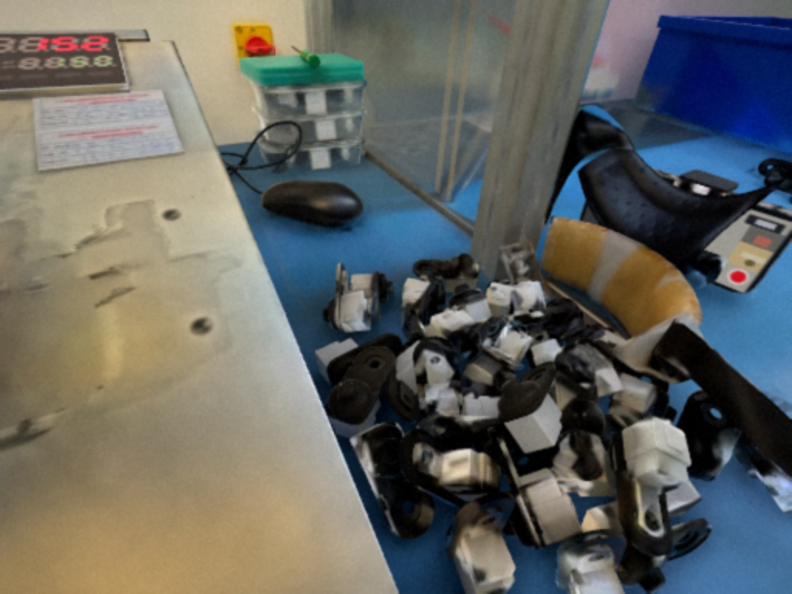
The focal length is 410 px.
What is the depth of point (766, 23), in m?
0.896
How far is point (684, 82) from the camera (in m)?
0.780
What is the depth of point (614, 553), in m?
0.158
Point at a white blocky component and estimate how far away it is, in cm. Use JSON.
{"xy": [548, 509], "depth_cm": 18.1}
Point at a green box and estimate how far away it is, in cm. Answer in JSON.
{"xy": [266, 67], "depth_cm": 45.6}
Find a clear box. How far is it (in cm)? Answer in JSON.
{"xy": [342, 129], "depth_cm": 53.4}
